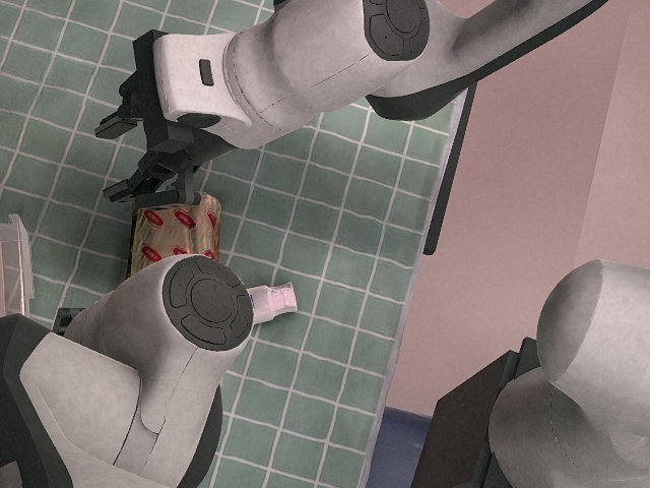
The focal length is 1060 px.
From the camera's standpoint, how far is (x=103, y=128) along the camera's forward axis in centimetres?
95.8

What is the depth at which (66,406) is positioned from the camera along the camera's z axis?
0.657 metres

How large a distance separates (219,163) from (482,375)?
1.221 ft

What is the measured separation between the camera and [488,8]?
837 mm

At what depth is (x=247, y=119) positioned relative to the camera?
81.0cm

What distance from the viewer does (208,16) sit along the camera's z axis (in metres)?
1.151

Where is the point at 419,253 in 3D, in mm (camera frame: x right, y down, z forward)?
(99, 10, 1101)

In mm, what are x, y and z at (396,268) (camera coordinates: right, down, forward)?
(74, 26, 1093)

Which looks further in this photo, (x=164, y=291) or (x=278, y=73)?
(x=278, y=73)

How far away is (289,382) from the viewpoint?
1.042 metres

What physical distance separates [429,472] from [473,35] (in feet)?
2.056

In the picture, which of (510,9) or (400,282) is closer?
(510,9)

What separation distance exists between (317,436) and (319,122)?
13.10 inches

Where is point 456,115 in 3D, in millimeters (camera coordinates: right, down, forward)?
(144, -140, 1155)

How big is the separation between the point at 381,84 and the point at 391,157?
0.359 metres

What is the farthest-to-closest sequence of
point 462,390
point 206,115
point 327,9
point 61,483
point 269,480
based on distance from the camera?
1. point 462,390
2. point 269,480
3. point 206,115
4. point 327,9
5. point 61,483

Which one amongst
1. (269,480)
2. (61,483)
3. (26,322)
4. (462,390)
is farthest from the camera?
(462,390)

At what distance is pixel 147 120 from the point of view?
31.99 inches

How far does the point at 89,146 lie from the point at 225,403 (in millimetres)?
301

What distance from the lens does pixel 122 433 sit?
26.46 inches

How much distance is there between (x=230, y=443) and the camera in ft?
3.344

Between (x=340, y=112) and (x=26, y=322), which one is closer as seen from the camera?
(x=26, y=322)

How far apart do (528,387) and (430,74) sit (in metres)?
0.335
